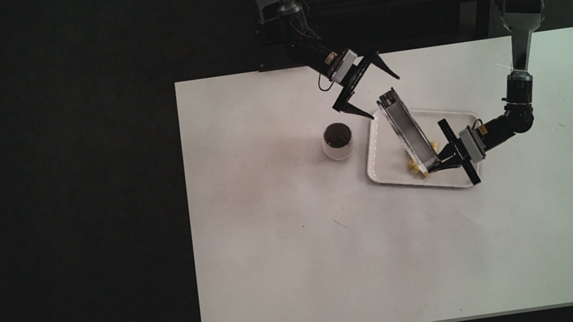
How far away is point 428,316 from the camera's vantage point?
424.8 cm

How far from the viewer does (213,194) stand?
4.406 metres

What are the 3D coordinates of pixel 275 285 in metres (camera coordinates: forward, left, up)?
(4.302, 0.025, -0.286)

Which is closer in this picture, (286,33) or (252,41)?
(286,33)

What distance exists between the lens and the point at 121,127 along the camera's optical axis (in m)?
5.330

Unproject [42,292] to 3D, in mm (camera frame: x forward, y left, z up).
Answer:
(5137, 668, -361)

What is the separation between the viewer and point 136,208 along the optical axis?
5.223m

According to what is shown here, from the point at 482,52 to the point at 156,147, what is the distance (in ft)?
3.836

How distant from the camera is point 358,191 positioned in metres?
4.386

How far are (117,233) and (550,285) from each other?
1423 mm

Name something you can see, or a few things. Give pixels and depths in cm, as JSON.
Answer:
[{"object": "silver sieve", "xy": [421, 145], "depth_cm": 410.9}, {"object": "silver cup", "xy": [332, 141], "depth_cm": 443.4}]

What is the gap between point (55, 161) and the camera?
5.299 metres

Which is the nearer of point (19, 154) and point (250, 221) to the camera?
point (250, 221)

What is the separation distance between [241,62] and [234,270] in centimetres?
119.8

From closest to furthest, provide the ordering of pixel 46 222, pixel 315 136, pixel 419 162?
pixel 419 162, pixel 315 136, pixel 46 222

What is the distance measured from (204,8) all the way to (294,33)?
1.301 metres

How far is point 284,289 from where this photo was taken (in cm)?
429.6

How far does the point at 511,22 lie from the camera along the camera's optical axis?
414.6 cm
